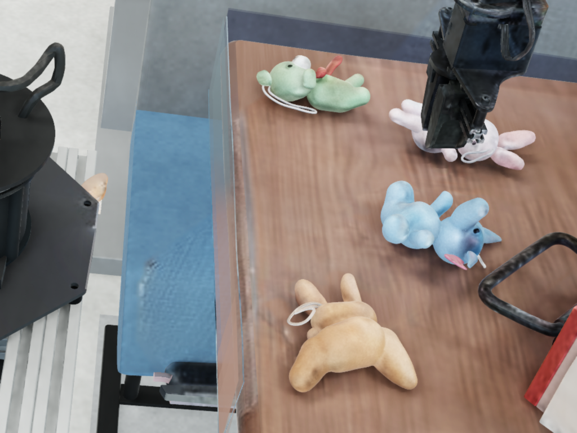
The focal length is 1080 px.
What's the depth of the blue stuffed elephant toy at column 413, row 223 in this frame?
(A) 15 centimeters
(B) 72 centimeters
(C) 33 centimeters
Answer:
B
Tell me the distance between the camera and point column 487, row 350.
(A) 41 centimeters
(B) 69 centimeters
Answer:
B
How far does the orange stuffed toy at column 339, row 341 lie from the point of view of this shot?
(A) 17 centimeters
(B) 9 centimeters
(C) 63 centimeters
(D) 33 centimeters
Answer:
C
